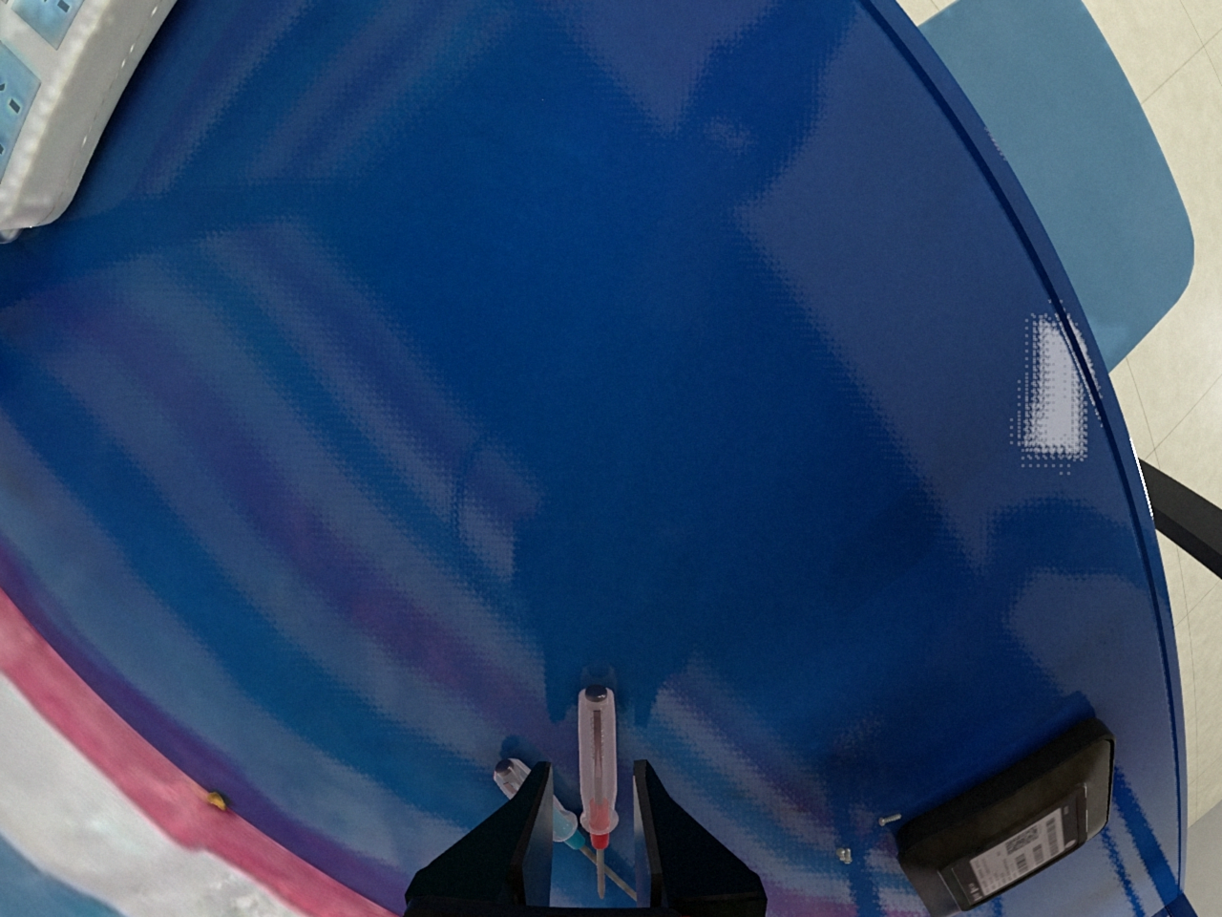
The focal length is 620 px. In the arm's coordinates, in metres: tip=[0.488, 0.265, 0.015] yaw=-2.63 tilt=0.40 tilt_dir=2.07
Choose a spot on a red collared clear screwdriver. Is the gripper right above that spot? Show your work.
Red collared clear screwdriver: pixel (604, 819)
Going straight down, the gripper lands at: (595, 786)
Error right in the picture ≈ 0.003 m
Error up in the picture ≈ -0.021 m
Picture right, in the arm's axes = (cos(yaw), sin(yaw)) = (cos(-2.63), sin(-2.63)) = (-0.872, -0.490)
Picture up, in the arm's axes = (-sin(yaw), cos(yaw)) = (0.490, -0.872)
Move = error right * picture right + error up * picture up = 0.003 * (-0.872, -0.490) + (-0.021) * (0.490, -0.872) = (-0.013, 0.017) m
New position = tip + move = (0.488, 0.265) + (-0.013, 0.017) = (0.475, 0.282) m
Distance to move = sqrt((-0.013)^2 + 0.017^2) = 0.021 m
Lined up (within 0.02 m)? 0.021 >= 0.02, so no
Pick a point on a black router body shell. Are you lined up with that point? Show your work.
Black router body shell: pixel (1090, 735)
Going straight down, the gripper lands at: (595, 786)
Error right in the picture ≈ 0.214 m
Error up in the picture ≈ -0.010 m, after correcting for the viewing angle (in raw pixels, the point is above the landing spot)
Picture right, in the arm's axes = (cos(yaw), sin(yaw)) = (cos(-2.63), sin(-2.63)) = (-0.872, -0.490)
Picture up, in the arm's axes = (-sin(yaw), cos(yaw)) = (0.490, -0.872)
Move = error right * picture right + error up * picture up = 0.214 * (-0.872, -0.490) + (-0.010) * (0.490, -0.872) = (-0.192, -0.096) m
New position = tip + move = (0.488, 0.265) + (-0.192, -0.096) = (0.296, 0.169) m
Distance to move = sqrt((-0.192)^2 + (-0.096)^2) = 0.215 m
Lined up (within 0.02 m)? 0.215 >= 0.02, so no
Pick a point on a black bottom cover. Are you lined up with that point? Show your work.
Black bottom cover: pixel (1021, 832)
Going straight down, the gripper lands at: (595, 786)
Error right in the picture ≈ 0.190 m
Error up in the picture ≈ -0.057 m
Picture right, in the arm's axes = (cos(yaw), sin(yaw)) = (cos(-2.63), sin(-2.63)) = (-0.872, -0.490)
Picture up, in the arm's axes = (-sin(yaw), cos(yaw)) = (0.490, -0.872)
Move = error right * picture right + error up * picture up = 0.190 * (-0.872, -0.490) + (-0.057) * (0.490, -0.872) = (-0.194, -0.043) m
New position = tip + move = (0.488, 0.265) + (-0.194, -0.043) = (0.294, 0.222) m
Distance to move = sqrt((-0.194)^2 + (-0.043)^2) = 0.199 m
Lined up (within 0.02 m)? 0.199 >= 0.02, so no
